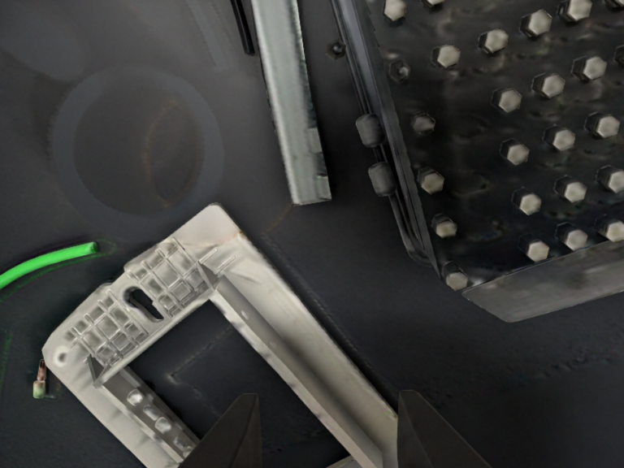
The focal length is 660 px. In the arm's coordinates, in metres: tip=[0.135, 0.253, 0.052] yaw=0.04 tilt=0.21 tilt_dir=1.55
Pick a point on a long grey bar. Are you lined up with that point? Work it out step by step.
Long grey bar: at (300, 142)
Going straight down, the gripper lands at: (321, 287)
Error right in the image ≈ -0.004 m
Error up in the image ≈ 0.042 m
Image right, in the arm's axes = (cos(yaw), sin(yaw)) = (cos(0.04), sin(0.04)) = (0.999, 0.040)
Image up, in the arm's axes = (-sin(yaw), cos(yaw)) = (-0.040, 0.999)
Move = error right * image right + error up * image up = -0.004 * (0.999, 0.040) + 0.042 * (-0.040, 0.999) = (-0.006, 0.042) m
Goal = tip + move = (0.135, 0.253) + (-0.006, 0.042) = (0.129, 0.295) m
Length of the move = sqrt((-0.006)^2 + 0.042^2) = 0.042 m
Lined up (within 0.02 m)? 0.042 >= 0.02, so no
